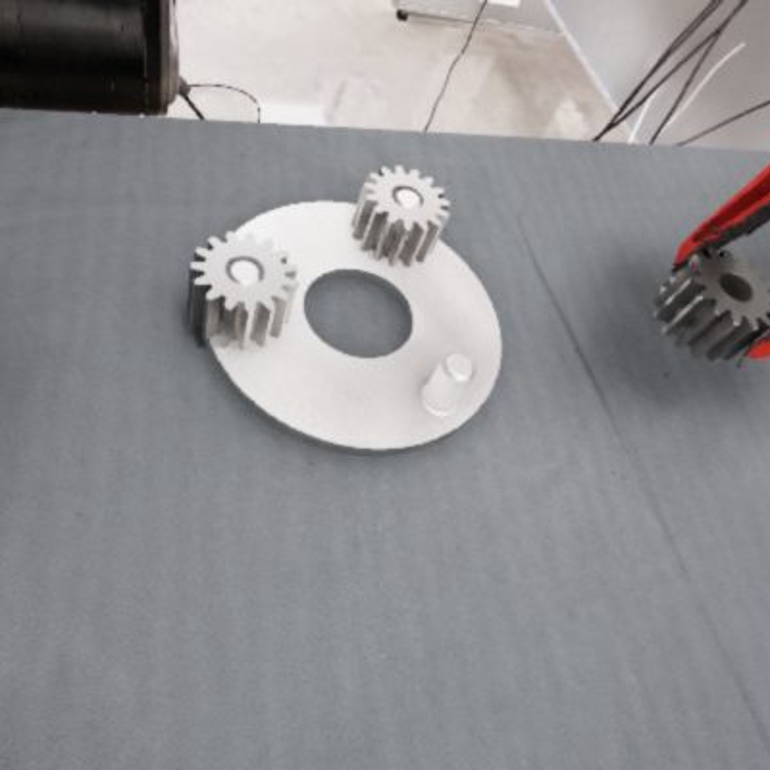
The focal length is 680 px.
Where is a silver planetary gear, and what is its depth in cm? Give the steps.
Position in the image: (718, 308)
Edges: (676, 346), (755, 267)
Size in pixels = √((755 − 676)² + (346 − 267)²) = 112 px
True size ≈ 4.7 cm
Distance from the camera = focal length × true size / size in pixels = 680 × 4.7 / 112 = 28.5 cm
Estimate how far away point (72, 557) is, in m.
0.226
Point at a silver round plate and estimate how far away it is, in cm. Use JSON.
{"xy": [439, 378], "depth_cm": 27.1}
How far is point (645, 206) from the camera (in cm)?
41.6
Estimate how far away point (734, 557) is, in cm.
29.4
